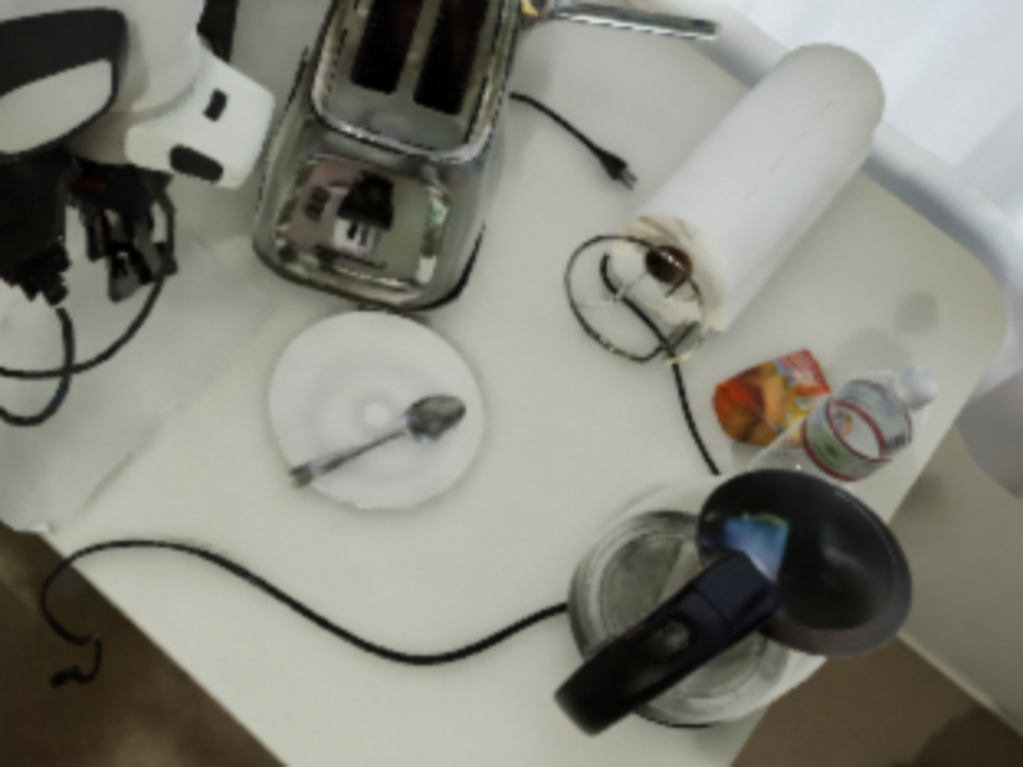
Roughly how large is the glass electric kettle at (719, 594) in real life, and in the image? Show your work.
True span ≈ 20.5 cm
Edges: (584, 662), (878, 515)
Span in pixels = √((878 - 584)² + (662 - 515)²) = 329 px
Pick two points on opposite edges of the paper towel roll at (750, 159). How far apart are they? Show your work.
True span ≈ 12.6 cm
Edges: (715, 126), (816, 220)
Span in pixels = √((816 - 715)² + (220 - 126)²) = 138 px
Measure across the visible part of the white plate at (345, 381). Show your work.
True span ≈ 17.0 cm
Edges: (300, 334), (452, 486)
Span in pixels = √((452 - 300)² + (486 - 334)²) = 215 px
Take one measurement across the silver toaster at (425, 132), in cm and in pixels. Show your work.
True span ≈ 17.5 cm
Edges: (292, 90), (504, 157)
Span in pixels = √((504 - 292)² + (157 - 90)²) = 222 px
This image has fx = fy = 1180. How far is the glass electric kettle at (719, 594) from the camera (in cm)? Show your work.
Depth = focal length · true span / span in pixels = 1180 · 20.5 / 329 = 73.5 cm
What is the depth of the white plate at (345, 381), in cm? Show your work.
Depth = focal length · true span / span in pixels = 1180 · 17.0 / 215 = 93.3 cm
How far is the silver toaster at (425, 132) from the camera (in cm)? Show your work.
Depth = focal length · true span / span in pixels = 1180 · 17.5 / 222 = 93.0 cm
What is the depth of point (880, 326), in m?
1.067
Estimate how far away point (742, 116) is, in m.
1.029
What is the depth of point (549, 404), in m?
0.969
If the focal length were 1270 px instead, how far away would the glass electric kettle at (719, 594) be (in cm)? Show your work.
Depth = focal length · true span / span in pixels = 1270 · 20.5 / 329 = 79.1 cm
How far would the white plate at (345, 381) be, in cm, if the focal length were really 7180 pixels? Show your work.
Depth = focal length · true span / span in pixels = 7180 · 17.0 / 215 = 567.7 cm
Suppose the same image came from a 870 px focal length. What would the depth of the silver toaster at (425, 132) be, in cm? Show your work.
Depth = focal length · true span / span in pixels = 870 · 17.5 / 222 = 68.6 cm
